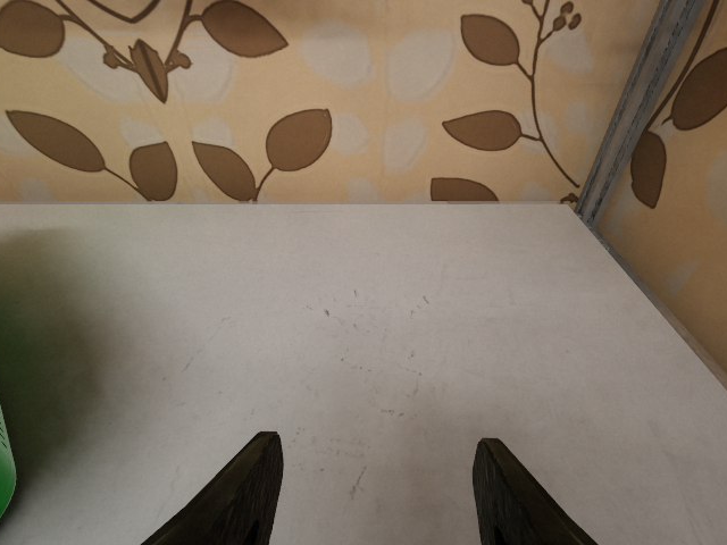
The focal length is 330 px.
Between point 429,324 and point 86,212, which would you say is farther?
point 86,212

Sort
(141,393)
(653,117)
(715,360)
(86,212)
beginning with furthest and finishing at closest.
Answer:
(86,212), (653,117), (715,360), (141,393)

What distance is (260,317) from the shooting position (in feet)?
1.07

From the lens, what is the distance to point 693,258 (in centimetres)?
34.0

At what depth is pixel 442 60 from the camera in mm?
403

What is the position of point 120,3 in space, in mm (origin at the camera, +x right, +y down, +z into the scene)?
(-268, -299, 393)

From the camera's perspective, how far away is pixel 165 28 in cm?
40.5

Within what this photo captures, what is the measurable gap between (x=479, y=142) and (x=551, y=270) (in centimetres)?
21.3

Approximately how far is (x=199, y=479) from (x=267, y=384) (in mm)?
72

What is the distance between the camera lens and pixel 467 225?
0.44 m

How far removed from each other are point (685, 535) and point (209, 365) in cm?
34.0

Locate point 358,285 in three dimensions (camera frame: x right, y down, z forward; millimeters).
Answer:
(-4, 14, 356)

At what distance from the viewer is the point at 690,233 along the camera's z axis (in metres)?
0.34

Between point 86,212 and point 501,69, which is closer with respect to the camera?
point 501,69

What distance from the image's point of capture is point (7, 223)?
48.4 cm

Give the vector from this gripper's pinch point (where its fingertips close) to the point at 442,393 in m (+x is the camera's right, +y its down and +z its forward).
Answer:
(0.058, 0.045, 0.162)

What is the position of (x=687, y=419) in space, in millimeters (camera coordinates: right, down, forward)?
(238, 108, 227)

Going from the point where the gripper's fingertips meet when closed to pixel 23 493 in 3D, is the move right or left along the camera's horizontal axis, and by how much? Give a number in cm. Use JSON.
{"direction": "left", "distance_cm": 21.5}

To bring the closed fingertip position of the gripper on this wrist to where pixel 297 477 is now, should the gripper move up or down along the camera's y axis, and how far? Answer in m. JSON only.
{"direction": "down", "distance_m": 0.082}

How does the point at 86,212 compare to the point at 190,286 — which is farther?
the point at 86,212

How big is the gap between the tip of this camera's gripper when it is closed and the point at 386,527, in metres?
0.14

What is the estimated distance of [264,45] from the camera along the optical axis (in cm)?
40.8

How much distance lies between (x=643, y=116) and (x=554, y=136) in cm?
10.0

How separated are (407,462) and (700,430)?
21.1 cm

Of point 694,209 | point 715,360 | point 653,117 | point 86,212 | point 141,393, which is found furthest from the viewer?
point 86,212

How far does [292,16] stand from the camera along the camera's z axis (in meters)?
0.39

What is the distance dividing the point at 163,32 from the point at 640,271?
66.0 cm
